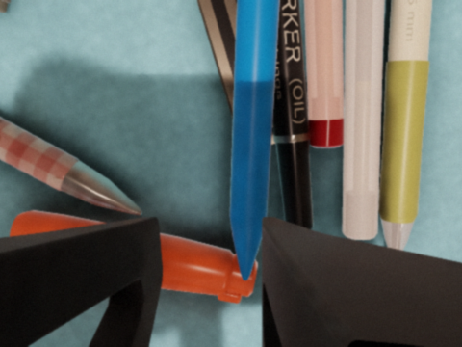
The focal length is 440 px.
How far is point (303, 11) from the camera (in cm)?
12.6
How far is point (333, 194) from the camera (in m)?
0.135
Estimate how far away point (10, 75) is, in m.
0.129
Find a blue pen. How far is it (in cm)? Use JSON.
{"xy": [256, 105], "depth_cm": 11.1}
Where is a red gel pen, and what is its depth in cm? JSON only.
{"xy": [328, 19], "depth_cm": 11.6}
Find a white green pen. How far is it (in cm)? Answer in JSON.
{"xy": [400, 86], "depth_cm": 11.8}
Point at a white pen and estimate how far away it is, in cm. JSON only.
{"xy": [365, 159], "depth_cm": 12.2}
